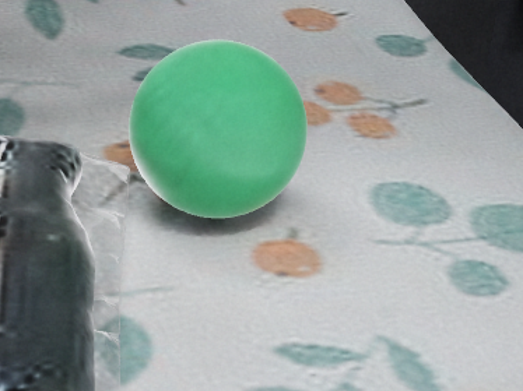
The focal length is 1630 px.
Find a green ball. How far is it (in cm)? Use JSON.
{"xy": [223, 150], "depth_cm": 53.5}
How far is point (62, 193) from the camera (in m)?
0.544
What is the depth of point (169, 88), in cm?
54.2
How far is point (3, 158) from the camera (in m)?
0.558
